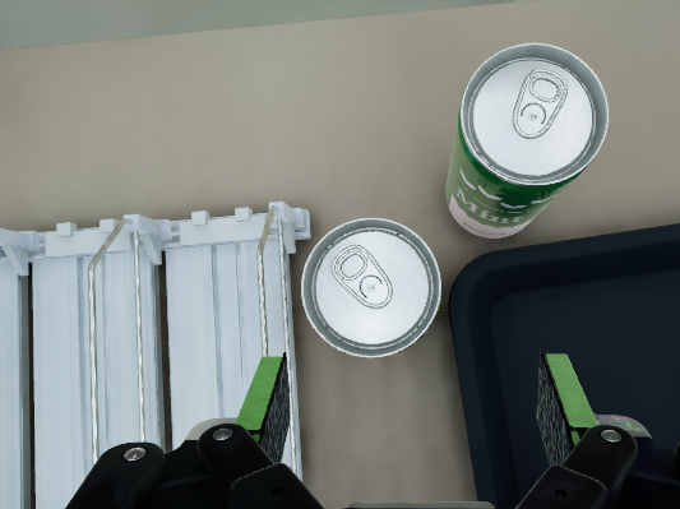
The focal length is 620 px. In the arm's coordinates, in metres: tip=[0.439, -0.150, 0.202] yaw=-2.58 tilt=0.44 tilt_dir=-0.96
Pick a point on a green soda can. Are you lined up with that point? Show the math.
Green soda can: at (507, 137)
Where the gripper would land: (416, 351)
Gap right in the image ~ 0.033 m
Gap up in the image ~ 0.081 m
Image right, in the arm's axes = (cos(yaw), sin(yaw)) = (cos(-2.58), sin(-2.58)) = (-0.846, -0.533)
Image up, in the arm's axes = (-sin(yaw), cos(yaw)) = (0.533, -0.846)
Move = gap right * image right + gap up * image up = 0.033 * (-0.846, -0.533) + 0.081 * (0.533, -0.846) = (0.015, -0.086) m
Target = tip + move = (0.439, -0.150) + (0.015, -0.086) = (0.454, -0.236) m
Distance to move = sqrt(0.015**2 + (-0.086)**2) = 0.087 m
Lined up (within 0.02 m)? 0.087 >= 0.02, so no
